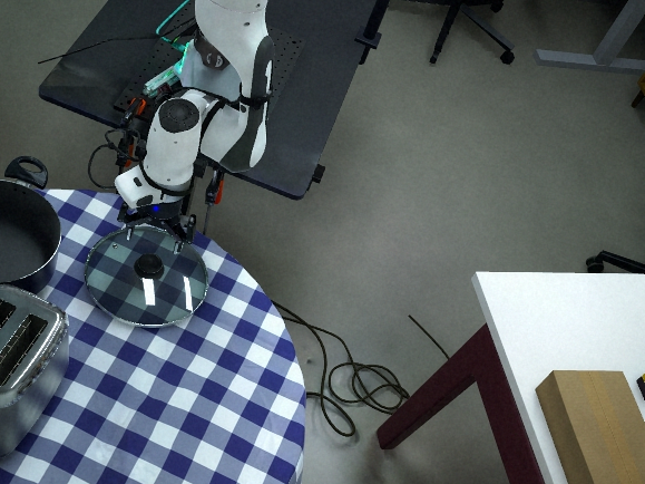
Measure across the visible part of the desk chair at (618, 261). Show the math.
Actual size ≈ 18.2 cm
Endpoints: (586, 261), (640, 262)
Size in pixels = √((640 - 586)² + (262 - 261)²) = 54 px
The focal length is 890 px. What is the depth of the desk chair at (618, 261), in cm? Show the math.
Depth = focal length · actual size / size in pixels = 890 · 18.2 / 54 = 300.0 cm
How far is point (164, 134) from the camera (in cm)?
144.7
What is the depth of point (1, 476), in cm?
146.4
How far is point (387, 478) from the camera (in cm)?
248.9
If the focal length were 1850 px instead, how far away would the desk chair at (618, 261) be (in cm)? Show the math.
Depth = focal length · actual size / size in pixels = 1850 · 18.2 / 54 = 623.5 cm
